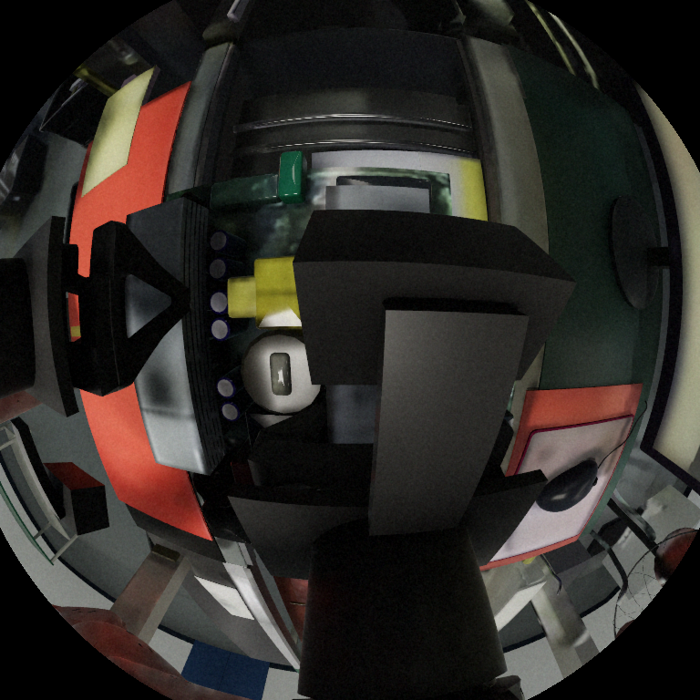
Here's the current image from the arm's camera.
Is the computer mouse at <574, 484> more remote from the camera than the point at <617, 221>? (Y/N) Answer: Y
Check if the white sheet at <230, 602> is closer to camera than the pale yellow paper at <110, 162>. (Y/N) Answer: N
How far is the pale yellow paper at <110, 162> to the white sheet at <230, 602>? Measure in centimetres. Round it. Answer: ~93 cm
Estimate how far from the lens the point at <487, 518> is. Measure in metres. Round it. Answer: ~0.07 m
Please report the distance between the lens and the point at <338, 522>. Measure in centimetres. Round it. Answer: ~7 cm
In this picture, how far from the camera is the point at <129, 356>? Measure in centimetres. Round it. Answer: ~8 cm
